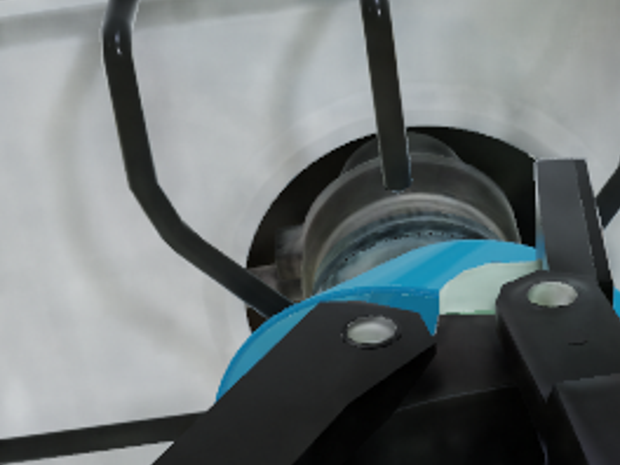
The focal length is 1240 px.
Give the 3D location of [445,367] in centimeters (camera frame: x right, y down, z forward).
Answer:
(1.3, 1.3, 12.3)

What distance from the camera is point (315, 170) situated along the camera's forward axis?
401 millimetres

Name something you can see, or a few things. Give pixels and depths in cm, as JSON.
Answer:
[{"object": "grating", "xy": [120, 69], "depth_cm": 27.4}]

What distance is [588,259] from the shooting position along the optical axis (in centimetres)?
13.6

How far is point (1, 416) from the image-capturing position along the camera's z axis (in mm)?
378

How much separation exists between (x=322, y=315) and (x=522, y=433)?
0.023 meters

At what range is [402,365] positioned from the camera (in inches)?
4.54

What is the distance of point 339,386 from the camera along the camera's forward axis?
11.3 cm

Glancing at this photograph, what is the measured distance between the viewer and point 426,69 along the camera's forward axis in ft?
1.077

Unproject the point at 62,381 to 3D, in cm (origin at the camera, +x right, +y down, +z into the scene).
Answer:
(-7.2, 4.3, 37.2)

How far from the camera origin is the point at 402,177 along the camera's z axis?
0.931 feet

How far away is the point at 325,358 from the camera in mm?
117
